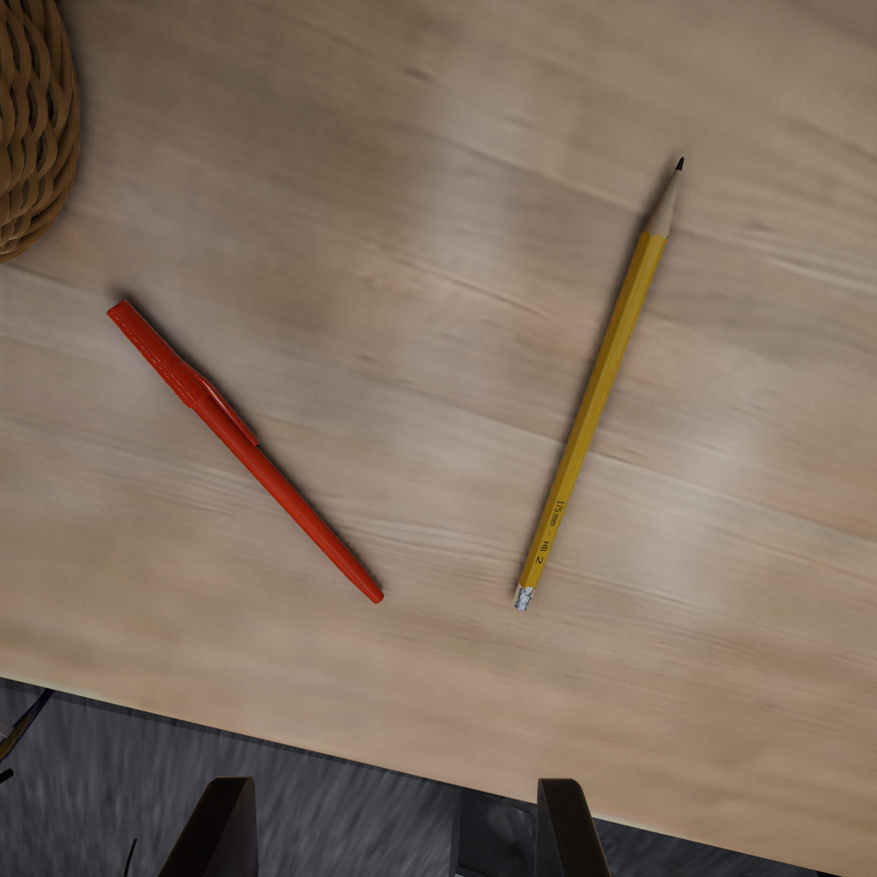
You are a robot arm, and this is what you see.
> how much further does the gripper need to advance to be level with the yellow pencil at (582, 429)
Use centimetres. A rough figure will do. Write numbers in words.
Eleven centimetres.
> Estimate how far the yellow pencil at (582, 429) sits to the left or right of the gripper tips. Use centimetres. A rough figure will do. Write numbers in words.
Six centimetres right.
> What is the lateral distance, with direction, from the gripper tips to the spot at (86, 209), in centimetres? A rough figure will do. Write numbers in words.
Ten centimetres left.
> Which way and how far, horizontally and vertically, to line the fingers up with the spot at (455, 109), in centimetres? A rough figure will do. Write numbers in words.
One centimetre right and fourteen centimetres up.
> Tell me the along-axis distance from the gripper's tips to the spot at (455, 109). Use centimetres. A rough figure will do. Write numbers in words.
Eight centimetres.
